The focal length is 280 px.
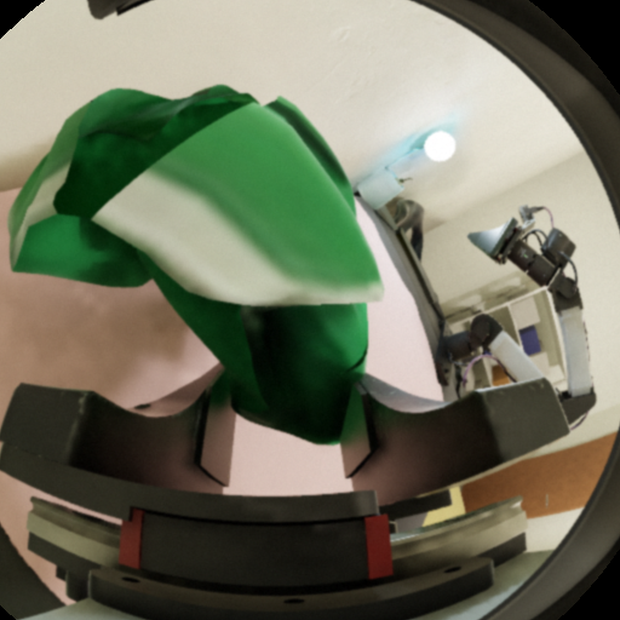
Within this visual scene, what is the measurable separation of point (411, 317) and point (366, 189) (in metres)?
0.300

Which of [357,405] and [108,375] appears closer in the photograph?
[357,405]

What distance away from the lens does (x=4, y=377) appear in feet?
0.274

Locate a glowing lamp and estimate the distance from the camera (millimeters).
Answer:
(384, 190), 565 millimeters

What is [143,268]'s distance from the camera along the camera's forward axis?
0.083 meters

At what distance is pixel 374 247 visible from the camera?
1.659 ft

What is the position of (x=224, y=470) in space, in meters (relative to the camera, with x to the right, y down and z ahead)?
(-0.035, 0.067, 0.098)

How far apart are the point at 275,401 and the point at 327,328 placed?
2.8 centimetres

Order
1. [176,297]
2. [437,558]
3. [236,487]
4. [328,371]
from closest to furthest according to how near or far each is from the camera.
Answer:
[437,558]
[176,297]
[328,371]
[236,487]

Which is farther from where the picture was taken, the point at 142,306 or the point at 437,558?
the point at 142,306

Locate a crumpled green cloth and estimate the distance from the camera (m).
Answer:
(286, 251), 0.044 m

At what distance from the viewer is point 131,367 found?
0.482 feet

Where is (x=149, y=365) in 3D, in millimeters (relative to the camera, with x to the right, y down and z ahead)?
(-104, 35, 156)

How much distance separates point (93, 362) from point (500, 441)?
7.37 inches

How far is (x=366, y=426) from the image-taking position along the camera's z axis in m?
0.082

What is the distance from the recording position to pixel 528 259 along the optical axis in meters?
0.458

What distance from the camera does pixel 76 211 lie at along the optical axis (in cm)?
7.9

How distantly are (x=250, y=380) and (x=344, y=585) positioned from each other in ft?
0.192

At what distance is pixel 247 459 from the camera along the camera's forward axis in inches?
7.09
